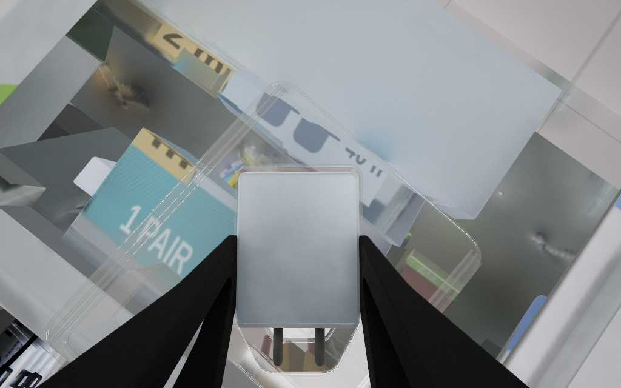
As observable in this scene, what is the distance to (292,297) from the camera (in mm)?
106

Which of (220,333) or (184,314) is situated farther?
(220,333)

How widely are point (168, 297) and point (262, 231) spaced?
1.63 inches

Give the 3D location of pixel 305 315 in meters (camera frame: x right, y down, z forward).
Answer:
(-0.002, 0.044, 0.105)

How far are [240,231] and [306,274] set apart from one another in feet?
0.095

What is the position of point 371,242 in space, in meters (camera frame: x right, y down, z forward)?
(0.021, 0.017, 0.101)

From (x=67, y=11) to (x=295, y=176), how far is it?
14.9 cm

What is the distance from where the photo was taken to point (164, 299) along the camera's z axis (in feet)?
0.233

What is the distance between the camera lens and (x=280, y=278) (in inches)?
4.19

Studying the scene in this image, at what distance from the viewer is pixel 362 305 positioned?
10.2 cm

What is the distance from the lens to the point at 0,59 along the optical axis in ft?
0.449

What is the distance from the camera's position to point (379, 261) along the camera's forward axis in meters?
0.089

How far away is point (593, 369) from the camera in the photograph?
0.340 ft

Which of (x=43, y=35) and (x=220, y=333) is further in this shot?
(x=43, y=35)

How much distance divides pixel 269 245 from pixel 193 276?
1.25 inches

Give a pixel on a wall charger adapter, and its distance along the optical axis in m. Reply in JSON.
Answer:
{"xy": [310, 211], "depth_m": 0.108}

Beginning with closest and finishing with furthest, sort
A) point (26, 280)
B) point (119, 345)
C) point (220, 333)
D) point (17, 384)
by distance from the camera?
point (119, 345)
point (220, 333)
point (26, 280)
point (17, 384)

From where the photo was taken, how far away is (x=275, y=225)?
0.108 m
